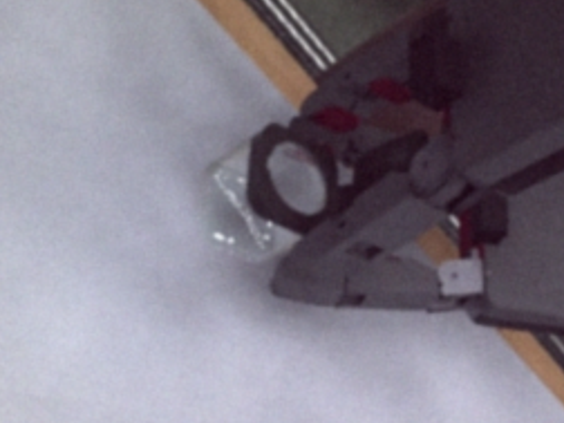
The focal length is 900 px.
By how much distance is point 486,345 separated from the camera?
855 mm

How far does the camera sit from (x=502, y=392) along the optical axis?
845mm

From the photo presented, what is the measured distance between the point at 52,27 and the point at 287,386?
0.31 meters

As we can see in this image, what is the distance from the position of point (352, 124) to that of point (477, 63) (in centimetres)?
16.4

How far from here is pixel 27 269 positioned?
1.911 ft

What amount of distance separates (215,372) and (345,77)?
230 mm

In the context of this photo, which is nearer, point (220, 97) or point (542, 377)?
point (220, 97)

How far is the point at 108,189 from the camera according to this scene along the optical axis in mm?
643

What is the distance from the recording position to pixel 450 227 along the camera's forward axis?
6.407ft

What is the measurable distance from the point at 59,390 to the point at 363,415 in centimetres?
26.0

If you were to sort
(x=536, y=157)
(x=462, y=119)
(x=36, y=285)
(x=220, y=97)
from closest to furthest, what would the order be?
(x=536, y=157) → (x=462, y=119) → (x=36, y=285) → (x=220, y=97)

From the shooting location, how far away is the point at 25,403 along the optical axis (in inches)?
21.67

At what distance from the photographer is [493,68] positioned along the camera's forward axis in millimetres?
505

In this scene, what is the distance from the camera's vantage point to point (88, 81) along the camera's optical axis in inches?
26.17

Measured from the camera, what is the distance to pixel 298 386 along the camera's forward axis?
0.69m

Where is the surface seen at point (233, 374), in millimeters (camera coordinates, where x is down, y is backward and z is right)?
(118, -654, -34)

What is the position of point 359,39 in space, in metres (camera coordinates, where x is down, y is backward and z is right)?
(-0.387, -2.008, 0.174)

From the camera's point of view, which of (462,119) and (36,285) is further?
(36,285)

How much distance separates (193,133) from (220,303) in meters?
0.14

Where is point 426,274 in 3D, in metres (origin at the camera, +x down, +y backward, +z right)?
(0.047, -0.666, 0.108)

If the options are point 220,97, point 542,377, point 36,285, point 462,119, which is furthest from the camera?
point 542,377

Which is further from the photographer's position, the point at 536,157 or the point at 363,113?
the point at 363,113

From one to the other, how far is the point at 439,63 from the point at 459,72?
17 mm
